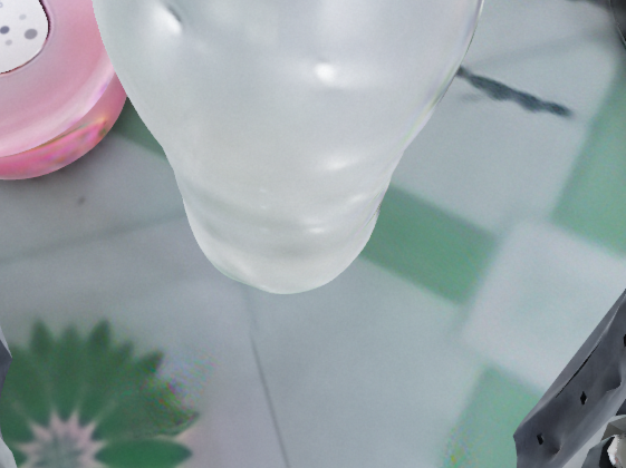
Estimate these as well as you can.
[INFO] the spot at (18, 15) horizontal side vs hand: left
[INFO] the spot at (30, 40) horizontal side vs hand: left
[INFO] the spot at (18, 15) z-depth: 266 mm
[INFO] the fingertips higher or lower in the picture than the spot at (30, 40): lower
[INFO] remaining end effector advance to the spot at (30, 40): 154 mm
